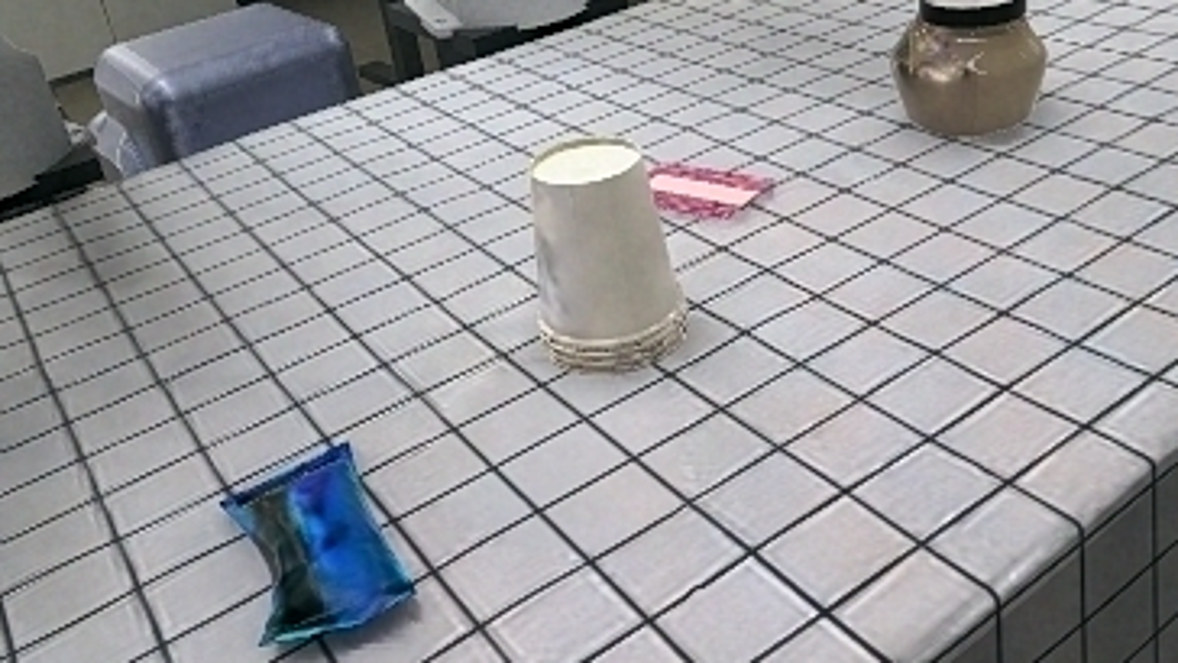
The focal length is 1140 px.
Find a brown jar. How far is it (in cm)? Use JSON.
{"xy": [966, 92], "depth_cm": 68.9}
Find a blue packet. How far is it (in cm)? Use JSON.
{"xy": [334, 525], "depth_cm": 43.2}
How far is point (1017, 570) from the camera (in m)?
0.390
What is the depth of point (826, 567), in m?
0.403
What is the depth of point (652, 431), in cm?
48.9
